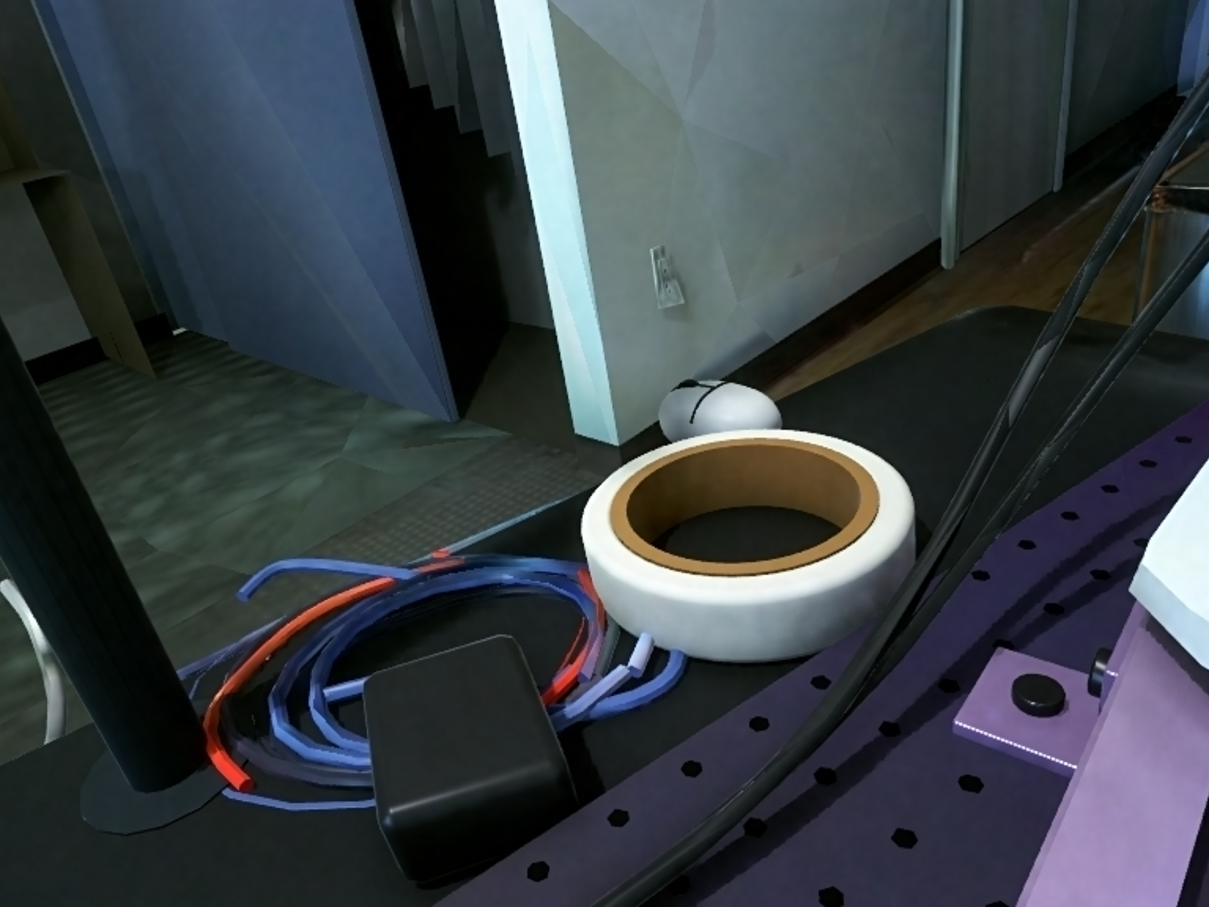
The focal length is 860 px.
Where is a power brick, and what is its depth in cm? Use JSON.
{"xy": [444, 764], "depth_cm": 23.6}
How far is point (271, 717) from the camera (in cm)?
30.5
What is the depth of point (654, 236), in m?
1.775
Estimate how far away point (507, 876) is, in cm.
22.3
